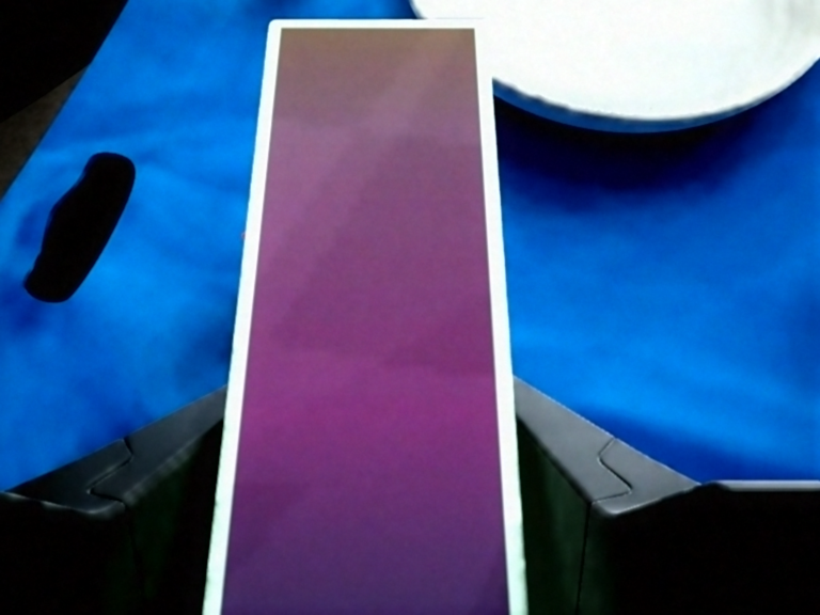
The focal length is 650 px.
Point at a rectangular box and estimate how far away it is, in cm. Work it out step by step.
Pixel: (371, 243)
Edges: (236, 316), (507, 316)
Apparent size = 507 - 236 = 271 px
Actual size ~ 3.7 cm
Depth = focal length * actual size / apparent size = 650 * 3.7 / 271 = 8.9 cm
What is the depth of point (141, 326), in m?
0.246
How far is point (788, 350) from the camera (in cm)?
24.4
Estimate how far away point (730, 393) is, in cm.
23.7
